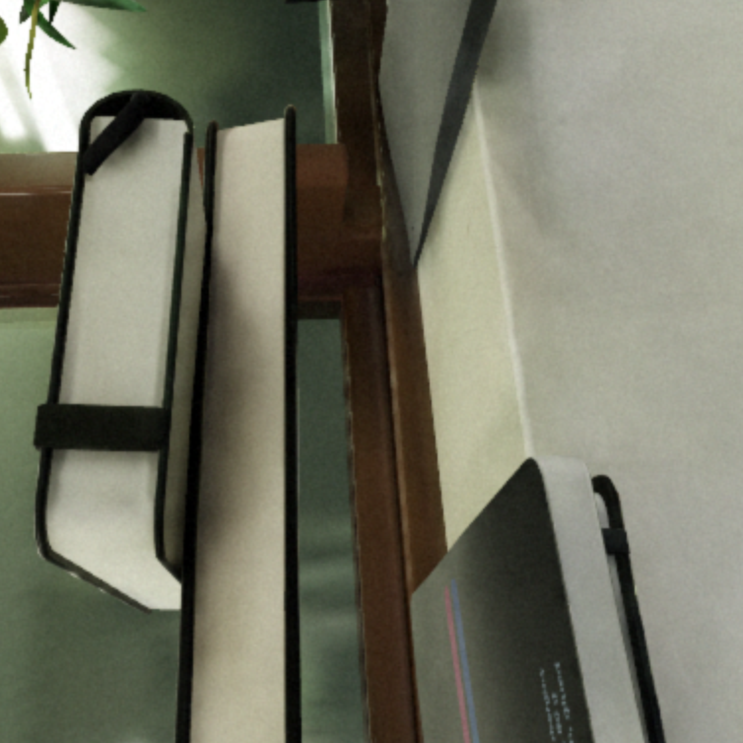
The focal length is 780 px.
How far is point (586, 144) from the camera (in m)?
0.317
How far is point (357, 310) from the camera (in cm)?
51.4
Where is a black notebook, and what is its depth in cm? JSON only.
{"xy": [121, 253], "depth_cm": 10.8}
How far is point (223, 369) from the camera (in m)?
0.128
